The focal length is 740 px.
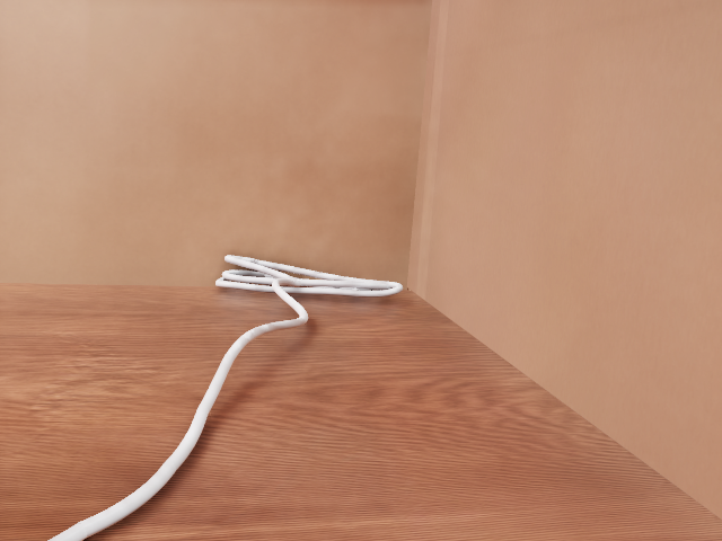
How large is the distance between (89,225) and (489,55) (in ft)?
1.483

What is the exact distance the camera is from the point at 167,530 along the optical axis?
1.091ft

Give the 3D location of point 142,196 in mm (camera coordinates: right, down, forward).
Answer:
(-238, -80, 803)

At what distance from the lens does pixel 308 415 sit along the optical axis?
47.8cm

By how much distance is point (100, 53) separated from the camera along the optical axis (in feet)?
2.508

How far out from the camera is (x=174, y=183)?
31.86 inches

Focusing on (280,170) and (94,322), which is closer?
(94,322)

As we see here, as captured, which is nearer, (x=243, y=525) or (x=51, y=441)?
(x=243, y=525)

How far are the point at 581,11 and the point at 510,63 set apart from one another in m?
0.115

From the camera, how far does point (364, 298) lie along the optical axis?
2.717ft

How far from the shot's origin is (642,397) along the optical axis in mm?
447

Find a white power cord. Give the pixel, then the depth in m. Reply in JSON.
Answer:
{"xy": [381, 286], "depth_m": 0.819}

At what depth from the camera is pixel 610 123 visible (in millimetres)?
488

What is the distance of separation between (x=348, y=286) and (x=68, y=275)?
304mm

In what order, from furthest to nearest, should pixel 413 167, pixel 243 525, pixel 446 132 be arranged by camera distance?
pixel 413 167
pixel 446 132
pixel 243 525

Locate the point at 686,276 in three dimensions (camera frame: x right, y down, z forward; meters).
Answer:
(0.182, 0.003, 0.412)

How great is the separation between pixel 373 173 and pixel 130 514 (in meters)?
0.583

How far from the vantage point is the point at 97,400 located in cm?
47.5
